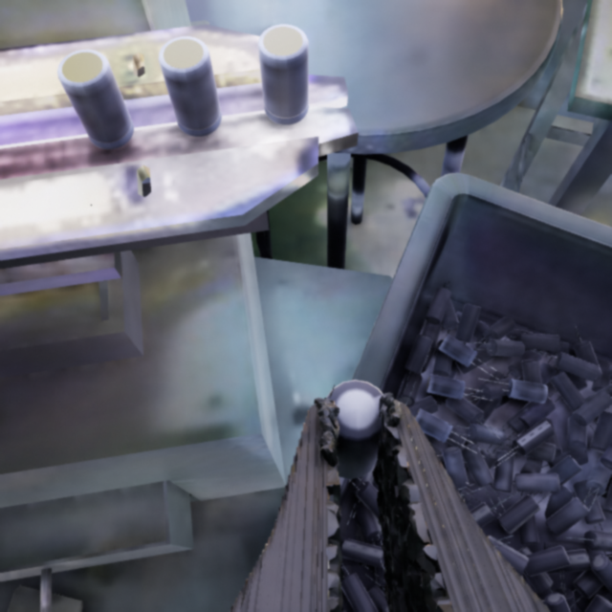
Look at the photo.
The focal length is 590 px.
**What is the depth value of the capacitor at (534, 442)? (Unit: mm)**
399 mm

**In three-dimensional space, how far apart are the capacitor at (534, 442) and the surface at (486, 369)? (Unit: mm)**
67 mm

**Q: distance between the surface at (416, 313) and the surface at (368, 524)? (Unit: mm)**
166 mm

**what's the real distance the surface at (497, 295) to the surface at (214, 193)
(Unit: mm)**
329 mm

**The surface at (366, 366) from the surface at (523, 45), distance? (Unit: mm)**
326 mm

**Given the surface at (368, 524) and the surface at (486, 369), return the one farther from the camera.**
The surface at (486, 369)

